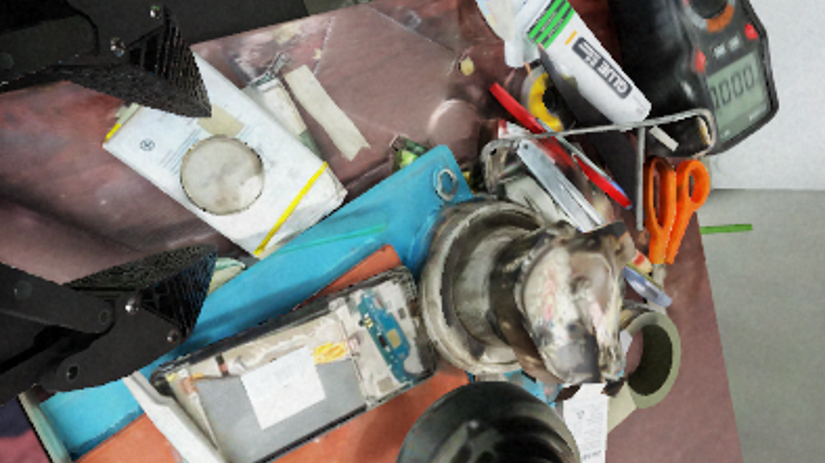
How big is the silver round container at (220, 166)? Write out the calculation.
Real size ≈ 4.0 cm
Opposite edges: (180, 174), (265, 174)
Size in the image = 265 - 180 = 85 px
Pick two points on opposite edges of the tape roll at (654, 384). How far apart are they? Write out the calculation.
Real size ≈ 8.2 cm
Opposite edges: (649, 310), (653, 406)
Size in the image = sqrt((653 - 649)^2 + (406 - 310)^2) = 96 px
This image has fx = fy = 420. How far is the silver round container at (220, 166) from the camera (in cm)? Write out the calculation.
Depth = focal length * real size / size in the image = 420 * 4.0 / 85 = 19.8 cm
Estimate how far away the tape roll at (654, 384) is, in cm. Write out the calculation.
Depth = focal length * real size / size in the image = 420 * 8.2 / 96 = 35.9 cm
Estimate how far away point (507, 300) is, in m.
0.21
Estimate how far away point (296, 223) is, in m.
0.24
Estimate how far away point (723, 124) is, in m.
0.30
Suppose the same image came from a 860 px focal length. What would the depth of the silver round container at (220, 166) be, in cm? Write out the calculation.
Depth = focal length * real size / size in the image = 860 * 4.0 / 85 = 40.5 cm
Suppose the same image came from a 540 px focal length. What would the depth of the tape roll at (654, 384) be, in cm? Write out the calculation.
Depth = focal length * real size / size in the image = 540 * 8.2 / 96 = 46.1 cm
